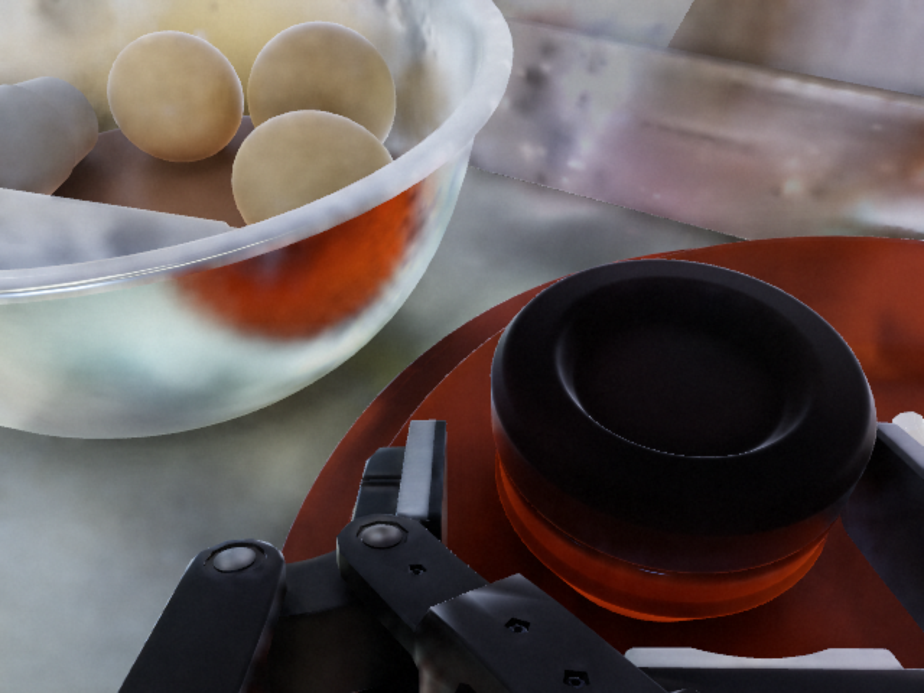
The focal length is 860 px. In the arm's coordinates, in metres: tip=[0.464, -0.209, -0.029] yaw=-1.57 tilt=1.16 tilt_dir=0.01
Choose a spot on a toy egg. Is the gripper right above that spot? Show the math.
Toy egg: at (160, 91)
Where the gripper would land: (620, 517)
Error right in the image ≈ -0.115 m
Error up in the image ≈ 0.110 m
Image right, in the arm's axes = (cos(yaw), sin(yaw)) = (cos(-1.57), sin(-1.57)) = (0.001, -1.000)
Image up, in the arm's axes = (-sin(yaw), cos(yaw)) = (1.000, 0.001)
Move = error right × image right + error up × image up = -0.115 × (0.001, -1.000) + 0.110 × (1.000, 0.001) = (0.110, 0.115) m
New position = tip + move = (0.464, -0.209) + (0.110, 0.115) = (0.574, -0.094) m
Length of the move = √(0.110² + 0.115²) = 0.159 m
Lined up (within 0.02 m)? 0.159 ≥ 0.02, so no
